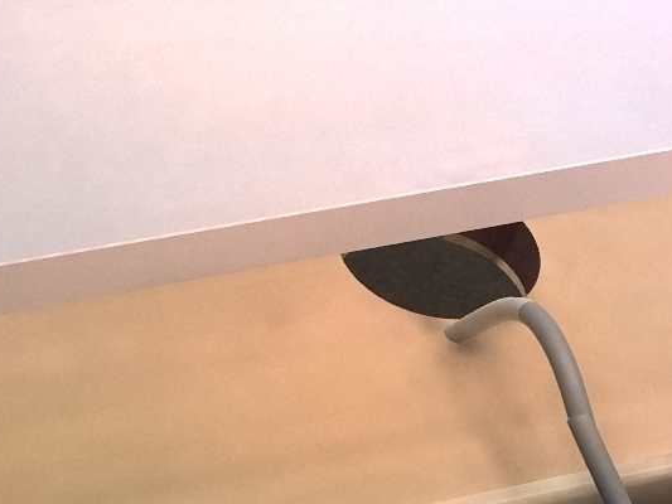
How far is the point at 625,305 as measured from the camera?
81.3cm

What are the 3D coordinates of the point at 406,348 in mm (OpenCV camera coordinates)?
(19, 26, 788)

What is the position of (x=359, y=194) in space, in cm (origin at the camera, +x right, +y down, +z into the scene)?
(0.7, -1.6, 80.3)

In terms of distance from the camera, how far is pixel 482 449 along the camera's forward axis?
764 millimetres

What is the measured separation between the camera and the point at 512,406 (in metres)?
0.777

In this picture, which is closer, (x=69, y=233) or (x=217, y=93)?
(x=69, y=233)

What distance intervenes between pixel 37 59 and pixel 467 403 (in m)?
0.164

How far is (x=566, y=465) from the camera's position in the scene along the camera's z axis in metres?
0.763

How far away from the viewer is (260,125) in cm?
82.0

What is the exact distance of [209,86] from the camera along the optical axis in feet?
2.721

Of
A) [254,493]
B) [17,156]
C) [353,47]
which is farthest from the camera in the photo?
[353,47]

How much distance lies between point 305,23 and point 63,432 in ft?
0.562

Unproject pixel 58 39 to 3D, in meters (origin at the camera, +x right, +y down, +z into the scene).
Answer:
(-0.081, -0.062, 0.836)

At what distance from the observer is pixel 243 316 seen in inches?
31.04

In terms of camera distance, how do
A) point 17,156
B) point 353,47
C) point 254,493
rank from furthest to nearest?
point 353,47 → point 17,156 → point 254,493

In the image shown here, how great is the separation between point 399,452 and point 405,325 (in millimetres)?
49

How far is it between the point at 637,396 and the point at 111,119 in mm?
167

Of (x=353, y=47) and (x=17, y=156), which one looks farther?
(x=353, y=47)

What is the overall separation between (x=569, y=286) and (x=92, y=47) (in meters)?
0.155

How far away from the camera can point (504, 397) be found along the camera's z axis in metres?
0.779

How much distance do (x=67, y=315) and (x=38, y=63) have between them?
8.7 cm

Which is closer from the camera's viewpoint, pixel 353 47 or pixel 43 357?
pixel 43 357

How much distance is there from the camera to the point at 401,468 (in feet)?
2.475
